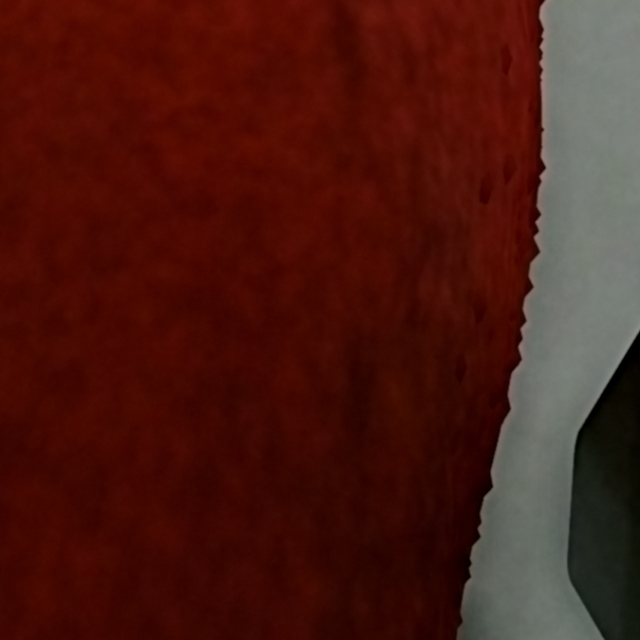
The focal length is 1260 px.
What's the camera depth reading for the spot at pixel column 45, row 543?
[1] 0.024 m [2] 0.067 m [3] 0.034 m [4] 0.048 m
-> 2
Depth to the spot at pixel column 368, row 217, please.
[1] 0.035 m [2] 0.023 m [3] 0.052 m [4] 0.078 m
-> 4
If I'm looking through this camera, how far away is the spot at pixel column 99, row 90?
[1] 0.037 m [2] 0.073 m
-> 2
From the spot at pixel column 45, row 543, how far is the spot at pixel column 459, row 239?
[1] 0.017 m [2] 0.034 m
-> 2
